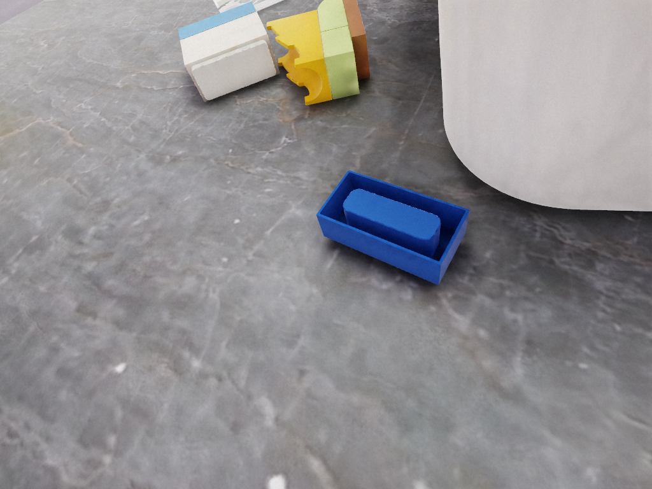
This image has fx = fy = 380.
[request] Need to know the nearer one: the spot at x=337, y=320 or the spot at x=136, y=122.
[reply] the spot at x=337, y=320
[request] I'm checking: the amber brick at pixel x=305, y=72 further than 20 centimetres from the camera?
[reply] yes
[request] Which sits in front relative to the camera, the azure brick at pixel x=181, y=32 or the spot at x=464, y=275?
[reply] the spot at x=464, y=275
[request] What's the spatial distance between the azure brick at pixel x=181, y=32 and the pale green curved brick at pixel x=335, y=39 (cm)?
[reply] 13.3 centimetres
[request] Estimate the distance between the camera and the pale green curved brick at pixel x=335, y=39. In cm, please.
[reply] 24.9 centimetres
